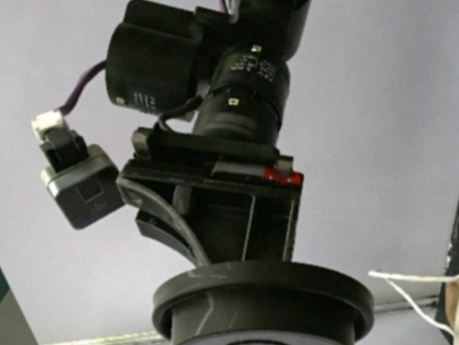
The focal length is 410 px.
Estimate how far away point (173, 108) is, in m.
0.29
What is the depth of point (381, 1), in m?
0.68
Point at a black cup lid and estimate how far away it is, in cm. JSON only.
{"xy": [280, 337], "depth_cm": 14.6}
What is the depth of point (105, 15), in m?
0.64
